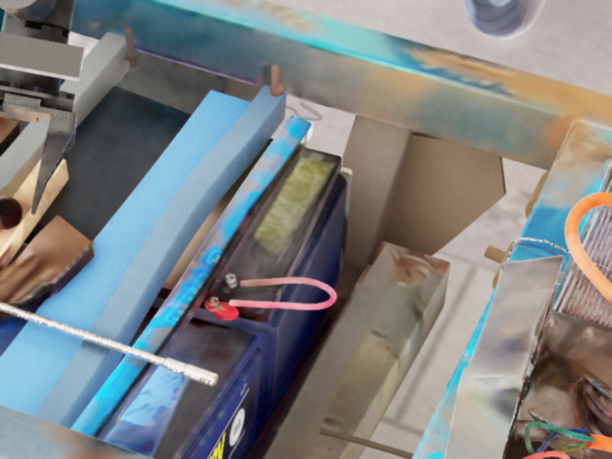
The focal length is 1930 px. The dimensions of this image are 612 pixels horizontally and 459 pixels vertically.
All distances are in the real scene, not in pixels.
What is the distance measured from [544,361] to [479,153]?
1.132 feet

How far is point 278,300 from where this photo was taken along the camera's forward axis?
5.599 ft

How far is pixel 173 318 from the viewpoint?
1.624m

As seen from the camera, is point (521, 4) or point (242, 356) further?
point (521, 4)

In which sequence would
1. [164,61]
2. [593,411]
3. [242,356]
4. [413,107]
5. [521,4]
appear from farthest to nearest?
[521,4], [164,61], [413,107], [242,356], [593,411]

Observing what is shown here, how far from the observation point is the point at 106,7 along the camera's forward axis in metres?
1.895

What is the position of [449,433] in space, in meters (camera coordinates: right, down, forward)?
(0.103, 0.146, 1.378)

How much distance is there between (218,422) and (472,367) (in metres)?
0.341

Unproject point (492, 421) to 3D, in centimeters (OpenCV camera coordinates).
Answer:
(13.0, 13.4, 134.4)

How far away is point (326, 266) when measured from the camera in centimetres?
185.9

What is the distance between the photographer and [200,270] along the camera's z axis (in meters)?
1.672

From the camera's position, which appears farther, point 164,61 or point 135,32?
point 164,61

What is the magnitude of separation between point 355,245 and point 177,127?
0.745 feet

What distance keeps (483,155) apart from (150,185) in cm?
32.8

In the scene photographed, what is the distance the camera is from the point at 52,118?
1586 mm

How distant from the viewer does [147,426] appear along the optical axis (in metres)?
1.567

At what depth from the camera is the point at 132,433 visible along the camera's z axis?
1.559 m

